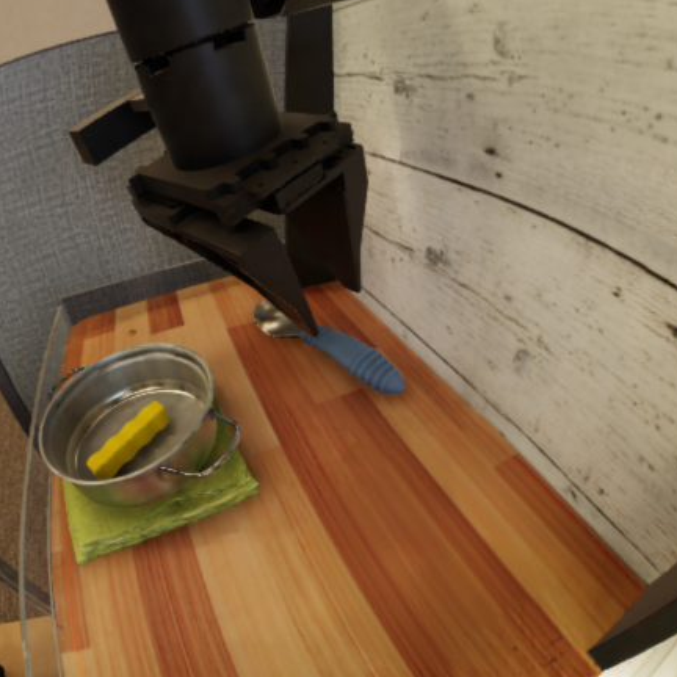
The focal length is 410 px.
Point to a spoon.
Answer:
(362, 359)

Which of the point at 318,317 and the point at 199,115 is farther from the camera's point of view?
the point at 318,317

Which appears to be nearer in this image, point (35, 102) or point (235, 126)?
point (235, 126)

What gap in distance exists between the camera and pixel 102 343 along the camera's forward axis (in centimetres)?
28.6

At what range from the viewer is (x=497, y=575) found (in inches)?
5.55

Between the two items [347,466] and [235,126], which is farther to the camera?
[347,466]

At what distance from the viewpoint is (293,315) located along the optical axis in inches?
8.49

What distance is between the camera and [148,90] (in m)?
0.134

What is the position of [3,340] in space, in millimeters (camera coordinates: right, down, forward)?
(-335, -1, 310)

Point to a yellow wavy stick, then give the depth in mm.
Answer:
[135, 431], 182 mm

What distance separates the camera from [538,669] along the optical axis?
0.104 m

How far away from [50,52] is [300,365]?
0.342 meters

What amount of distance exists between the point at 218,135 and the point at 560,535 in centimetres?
23.2

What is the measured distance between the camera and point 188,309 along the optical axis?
1.059ft

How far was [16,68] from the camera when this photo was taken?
0.211 meters

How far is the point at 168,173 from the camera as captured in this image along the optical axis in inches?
6.66

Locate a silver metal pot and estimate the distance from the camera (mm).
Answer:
(83, 422), 199 mm

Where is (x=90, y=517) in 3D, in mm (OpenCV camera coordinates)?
(-119, 84, 155)

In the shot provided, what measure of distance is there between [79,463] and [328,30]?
32.0 cm

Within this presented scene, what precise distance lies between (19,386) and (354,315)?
14.11 inches
